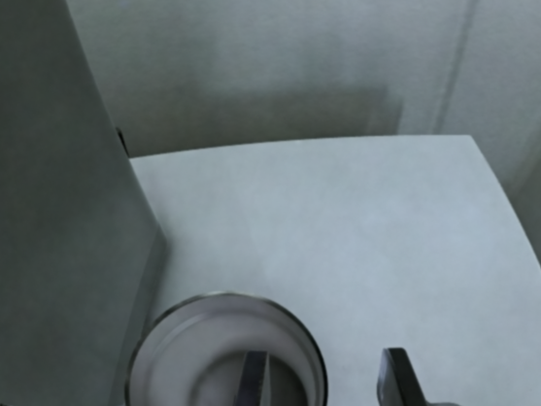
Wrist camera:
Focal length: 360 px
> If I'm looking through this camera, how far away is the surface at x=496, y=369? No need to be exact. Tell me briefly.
The surface at x=496, y=369 appears at a camera distance of 20 centimetres.
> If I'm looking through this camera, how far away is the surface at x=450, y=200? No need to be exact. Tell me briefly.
The surface at x=450, y=200 appears at a camera distance of 30 centimetres.
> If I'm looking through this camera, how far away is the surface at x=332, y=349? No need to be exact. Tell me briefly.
The surface at x=332, y=349 appears at a camera distance of 23 centimetres.
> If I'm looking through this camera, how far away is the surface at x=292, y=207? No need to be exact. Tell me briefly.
The surface at x=292, y=207 appears at a camera distance of 31 centimetres.
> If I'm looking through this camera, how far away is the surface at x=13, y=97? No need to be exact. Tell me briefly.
The surface at x=13, y=97 appears at a camera distance of 11 centimetres.
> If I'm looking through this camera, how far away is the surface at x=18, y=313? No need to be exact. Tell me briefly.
The surface at x=18, y=313 appears at a camera distance of 12 centimetres.
